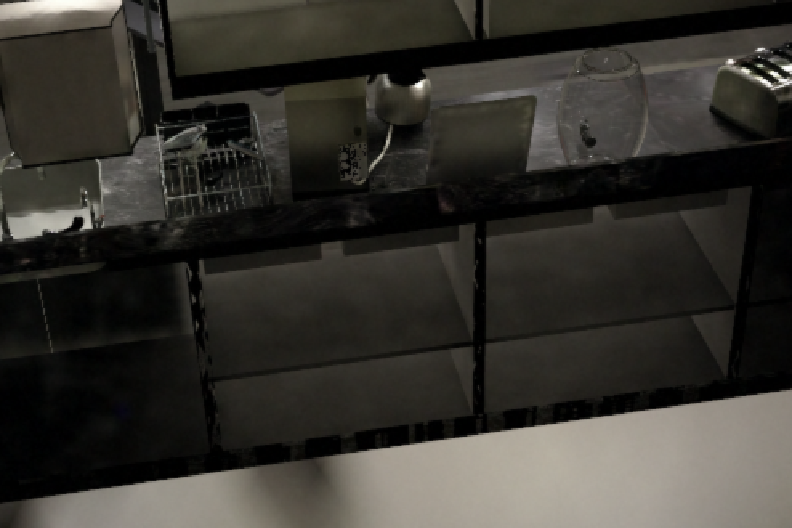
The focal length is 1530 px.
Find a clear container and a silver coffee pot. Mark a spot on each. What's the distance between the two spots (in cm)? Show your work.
Clear container: pixel (597, 127), depth ≈ 407.9 cm
Silver coffee pot: pixel (408, 106), depth ≈ 443.8 cm
Difference in the image plane ≈ 48.5 cm
Depth difference = 443.8 − 407.9 = 35.9 cm
Total distance = √(difference in the image plane² + depth difference²) = √(48.5² + 35.9²) = 60.3 cm
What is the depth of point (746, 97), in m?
4.336
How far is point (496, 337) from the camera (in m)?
4.454
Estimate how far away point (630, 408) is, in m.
4.709
